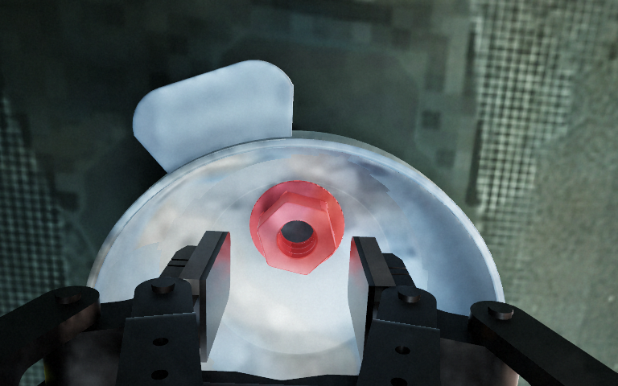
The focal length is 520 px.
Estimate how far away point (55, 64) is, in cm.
16.9
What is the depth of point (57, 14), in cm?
16.5
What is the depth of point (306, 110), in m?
0.175
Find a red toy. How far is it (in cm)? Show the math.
Position in the image: (307, 199)
Edges: (260, 253), (333, 196)
Size in pixels = √((333 − 260)² + (253 − 196)²) = 93 px
Physical size ≈ 3.3 cm
Distance from the camera = focal length × physical size ÷ size in pixels = 520 × 3.3 ÷ 93 = 18.5 cm
